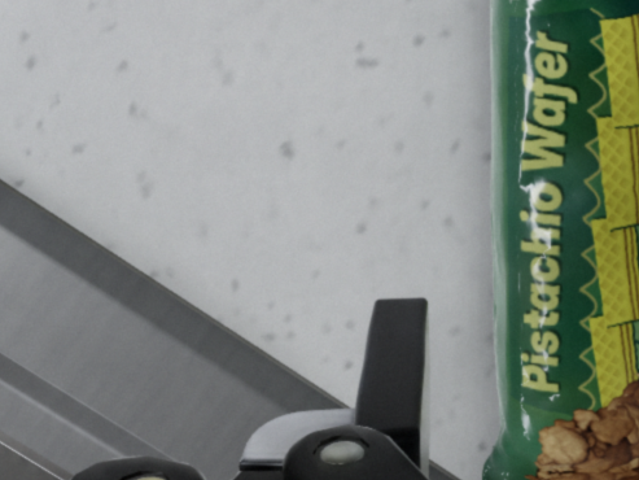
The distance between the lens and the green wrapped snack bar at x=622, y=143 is 0.190 m.
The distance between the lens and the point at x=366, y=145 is 0.222 m.
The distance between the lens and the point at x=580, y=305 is 0.200 m.
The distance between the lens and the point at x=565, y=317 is 0.201 m.
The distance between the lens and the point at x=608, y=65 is 0.186 m.
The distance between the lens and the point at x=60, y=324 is 0.236 m.
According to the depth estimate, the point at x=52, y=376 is 0.240 m from the camera.
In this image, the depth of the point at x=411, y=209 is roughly 0.225 m.
